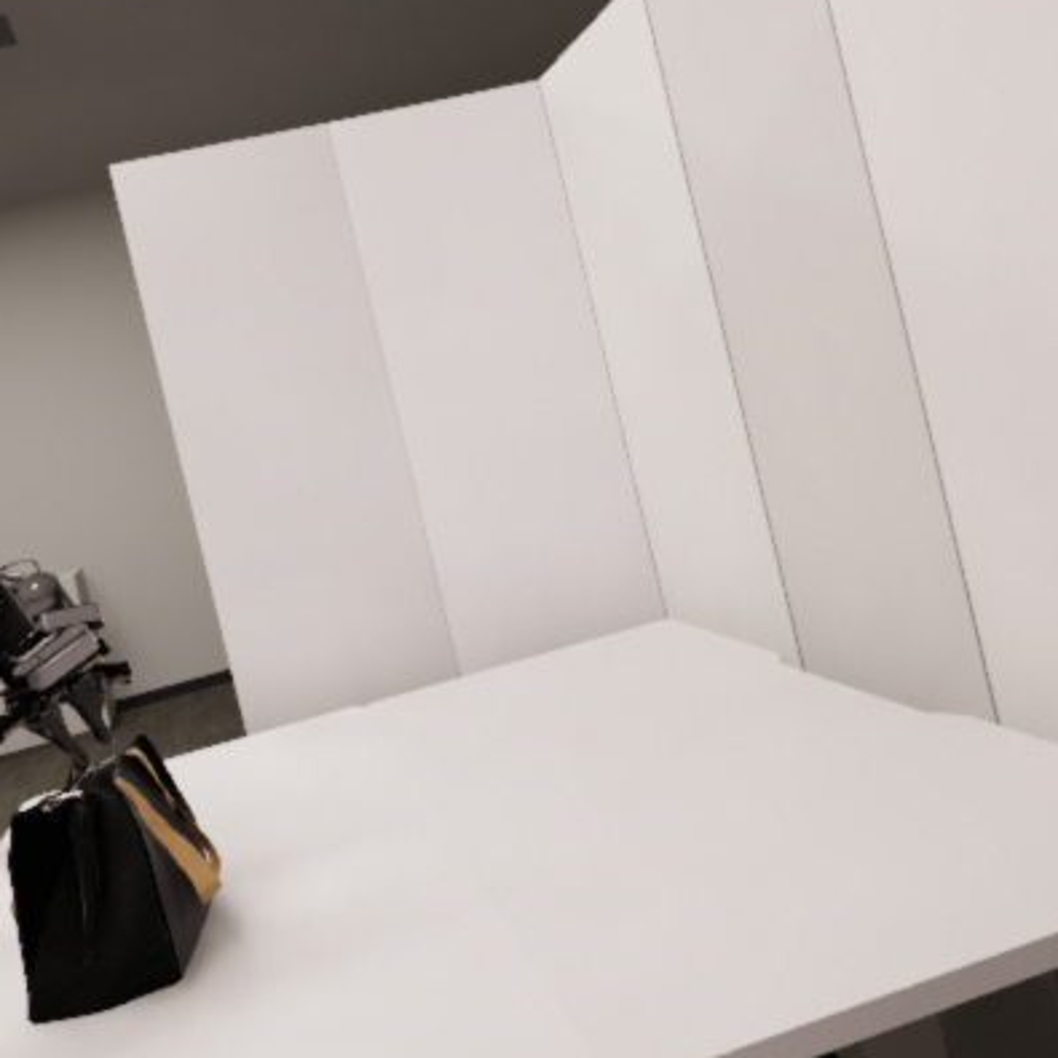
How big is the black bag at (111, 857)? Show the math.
Physical size ≈ 24.3 cm
Edge pixels: (97, 760), (133, 1001)
Apparent size = √((133 − 97)² + (1001 − 760)²) = 244 px
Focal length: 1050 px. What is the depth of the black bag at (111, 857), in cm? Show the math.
Depth = focal length × physical size ÷ apparent size = 1050 × 24.3 ÷ 244 = 104.6 cm
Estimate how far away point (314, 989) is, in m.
0.94
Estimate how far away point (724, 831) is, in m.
1.06
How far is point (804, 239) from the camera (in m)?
1.34
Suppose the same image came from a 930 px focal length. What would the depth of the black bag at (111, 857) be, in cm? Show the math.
Depth = focal length × physical size ÷ apparent size = 930 × 24.3 ÷ 244 = 92.6 cm
